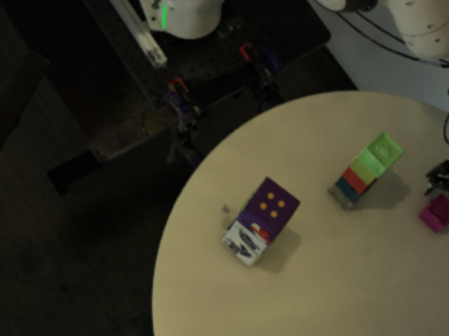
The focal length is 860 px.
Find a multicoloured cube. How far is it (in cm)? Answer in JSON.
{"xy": [267, 225], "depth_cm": 149.6}
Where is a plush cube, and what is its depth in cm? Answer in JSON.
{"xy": [246, 258], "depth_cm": 167.8}
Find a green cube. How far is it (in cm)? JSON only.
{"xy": [382, 157], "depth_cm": 157.1}
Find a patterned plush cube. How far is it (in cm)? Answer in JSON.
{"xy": [235, 231], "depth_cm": 160.9}
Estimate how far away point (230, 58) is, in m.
1.90
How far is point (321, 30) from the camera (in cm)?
199.7
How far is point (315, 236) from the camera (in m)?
1.76
